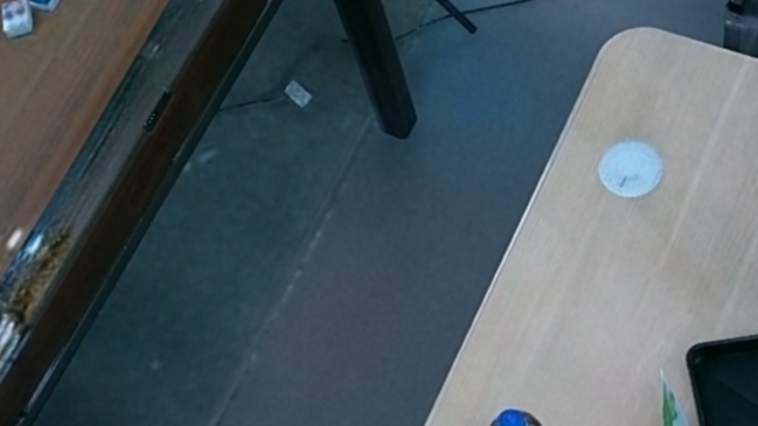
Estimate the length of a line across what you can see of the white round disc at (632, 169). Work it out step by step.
Actual span ≈ 7.7 cm
Edges: (599, 169), (663, 169)
Span in the image = 663 − 599 = 64 px
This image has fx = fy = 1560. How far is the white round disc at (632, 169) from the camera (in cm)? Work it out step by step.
Distance = focal length × actual span / span in the image = 1560 × 7.7 / 64 = 187.7 cm
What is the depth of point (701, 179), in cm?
186.6
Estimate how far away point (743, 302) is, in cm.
179.5
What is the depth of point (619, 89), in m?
1.93
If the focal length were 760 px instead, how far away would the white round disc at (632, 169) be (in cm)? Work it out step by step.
Distance = focal length × actual span / span in the image = 760 × 7.7 / 64 = 91.4 cm
